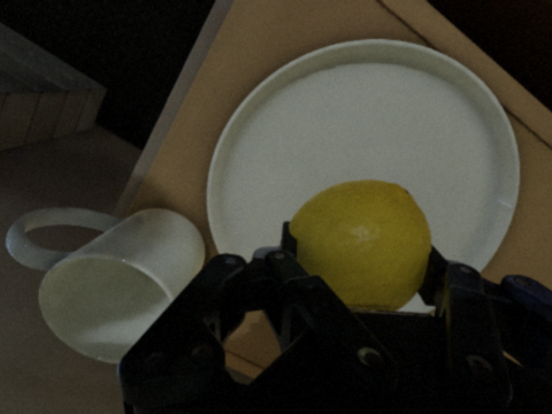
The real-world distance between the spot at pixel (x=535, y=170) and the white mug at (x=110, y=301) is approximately 38.1 centimeters.
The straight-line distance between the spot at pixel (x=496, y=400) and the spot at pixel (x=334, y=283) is 7.1 centimeters.
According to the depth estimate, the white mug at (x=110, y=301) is 26.0 centimeters from the camera.
